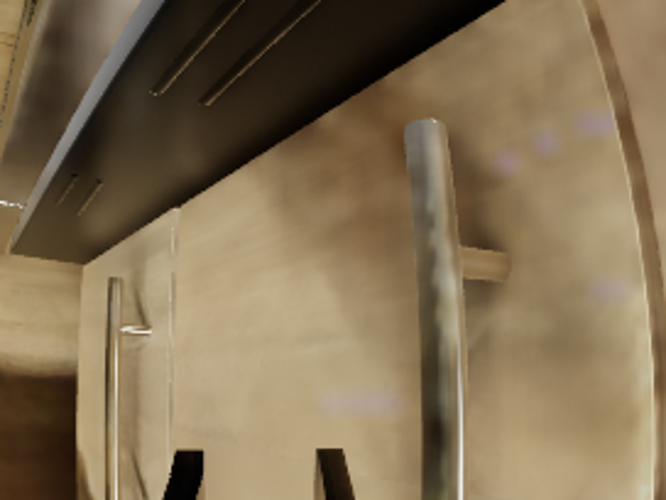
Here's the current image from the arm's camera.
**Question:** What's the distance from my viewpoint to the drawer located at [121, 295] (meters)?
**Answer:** It's 0.375 m away.

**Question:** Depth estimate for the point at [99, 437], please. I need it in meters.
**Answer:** Estimated at 0.480 m.

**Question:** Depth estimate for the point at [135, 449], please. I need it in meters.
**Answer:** 0.392 m.

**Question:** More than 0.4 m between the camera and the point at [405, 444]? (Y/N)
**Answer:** N

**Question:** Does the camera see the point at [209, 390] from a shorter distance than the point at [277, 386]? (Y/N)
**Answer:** N

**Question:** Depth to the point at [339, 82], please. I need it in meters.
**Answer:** It's about 0.246 m away.

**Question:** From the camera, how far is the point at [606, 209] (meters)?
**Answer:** Roughly 0.133 m.

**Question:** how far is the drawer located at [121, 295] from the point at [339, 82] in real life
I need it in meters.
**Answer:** Looks like 0.229 m.

